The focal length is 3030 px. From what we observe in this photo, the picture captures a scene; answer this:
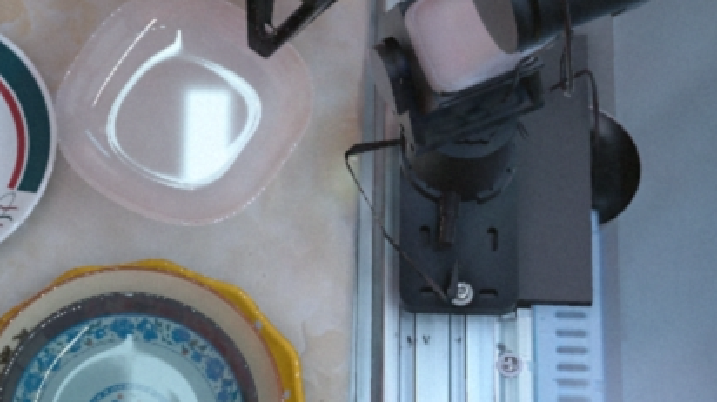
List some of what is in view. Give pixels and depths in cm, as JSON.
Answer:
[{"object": "clear pinkish plate", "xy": [174, 150], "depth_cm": 177.2}]

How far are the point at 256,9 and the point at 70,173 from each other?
0.156m

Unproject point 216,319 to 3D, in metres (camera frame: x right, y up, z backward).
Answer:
(-0.082, -0.068, -1.745)

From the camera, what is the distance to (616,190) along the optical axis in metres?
1.876

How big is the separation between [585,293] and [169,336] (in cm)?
24.7

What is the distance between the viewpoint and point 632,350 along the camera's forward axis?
5.841 ft

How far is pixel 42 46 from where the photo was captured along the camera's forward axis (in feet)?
6.095

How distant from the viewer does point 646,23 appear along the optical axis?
187.8cm

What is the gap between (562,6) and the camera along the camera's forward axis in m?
1.441

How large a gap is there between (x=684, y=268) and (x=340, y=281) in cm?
20.5

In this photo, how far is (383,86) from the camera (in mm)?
1723

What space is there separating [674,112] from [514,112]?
0.482ft

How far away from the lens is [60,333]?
173.9 cm

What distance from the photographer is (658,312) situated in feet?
5.879

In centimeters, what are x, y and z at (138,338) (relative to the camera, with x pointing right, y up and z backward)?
(-12.7, -7.9, -174.7)
